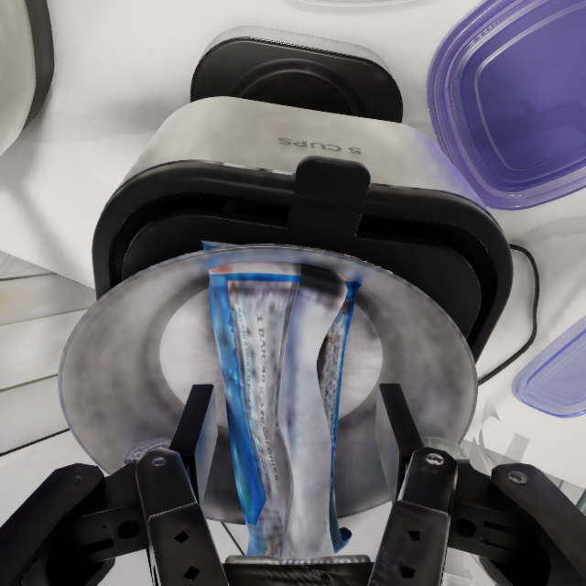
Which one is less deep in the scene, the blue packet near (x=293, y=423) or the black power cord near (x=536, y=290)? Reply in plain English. The nearer to the camera, of the blue packet near (x=293, y=423) and the black power cord near (x=536, y=290), is the blue packet.
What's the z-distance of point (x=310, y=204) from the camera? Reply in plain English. The estimated depth of point (x=310, y=204) from the camera is 0.151 m.
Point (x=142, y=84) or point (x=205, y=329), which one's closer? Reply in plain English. Of point (x=205, y=329) and point (x=142, y=84), the camera is closer to point (x=205, y=329).
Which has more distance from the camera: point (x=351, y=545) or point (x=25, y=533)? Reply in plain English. Of the pair point (x=25, y=533) and point (x=351, y=545), the one farther out is point (x=351, y=545).
